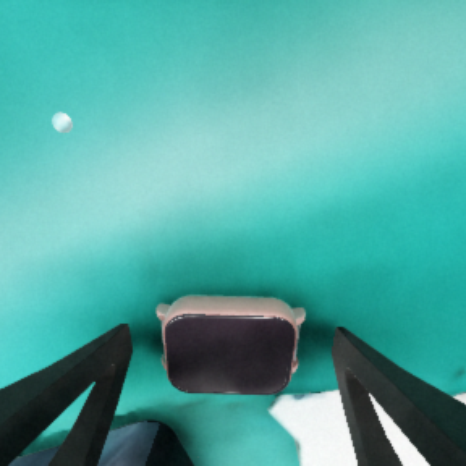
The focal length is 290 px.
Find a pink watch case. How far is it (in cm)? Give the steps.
Position in the image: (251, 347)
Edges: (163, 343), (297, 347)
Size in pixels = sqrt((297 - 163)^2 + (347 - 343)^2) = 134 px
Physical size ≈ 4.6 cm
Distance = focal length * physical size / size in pixels = 290 * 4.6 / 134 = 10.0 cm
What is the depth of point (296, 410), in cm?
12.8
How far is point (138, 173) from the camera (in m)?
0.091
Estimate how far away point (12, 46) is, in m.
0.077
